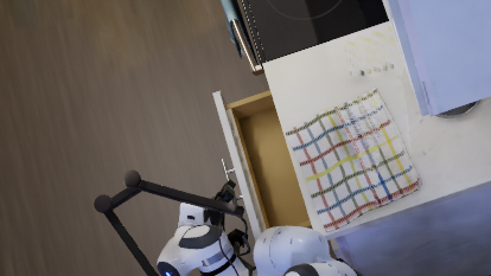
- Confirm or deny: the white checkered dish cloth is wider than 0.2 m.
a. No
b. Yes
- b. Yes
- What's the range from the camera to the white checkered dish cloth?
a. 4.18 m
b. 6.98 m
- a. 4.18 m
